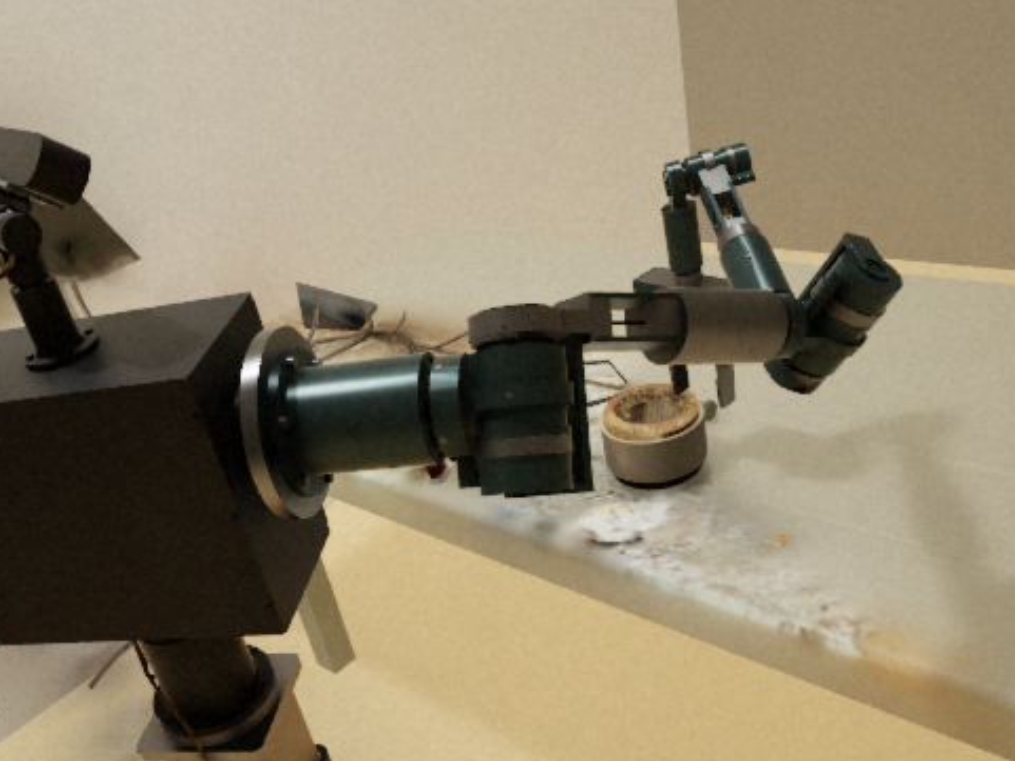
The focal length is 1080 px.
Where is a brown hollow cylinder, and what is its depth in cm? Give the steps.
Pixel: (659, 452)
Edges: (648, 383), (659, 488)
Size in the image = sqrt((659 - 648)**2 + (488 - 383)**2) = 106 px
Real size ~ 15.6 cm
Depth = focal length * real size / size in the image = 1080 * 15.6 / 106 = 158.9 cm
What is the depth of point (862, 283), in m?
0.944
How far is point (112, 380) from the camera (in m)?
0.867
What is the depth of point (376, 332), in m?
2.162
